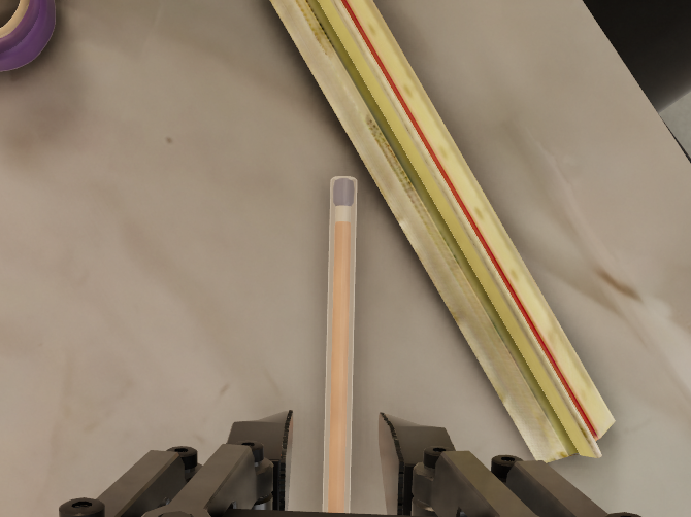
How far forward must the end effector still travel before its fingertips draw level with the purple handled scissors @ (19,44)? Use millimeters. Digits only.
26

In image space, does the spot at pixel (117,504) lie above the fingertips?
Nope

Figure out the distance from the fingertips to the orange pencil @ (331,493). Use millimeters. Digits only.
23

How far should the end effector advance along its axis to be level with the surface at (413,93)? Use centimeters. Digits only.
2.5

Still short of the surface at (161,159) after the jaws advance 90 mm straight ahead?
Nope

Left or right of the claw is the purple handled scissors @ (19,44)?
left

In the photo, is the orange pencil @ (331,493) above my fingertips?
Nope

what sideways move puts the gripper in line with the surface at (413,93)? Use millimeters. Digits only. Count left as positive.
-22

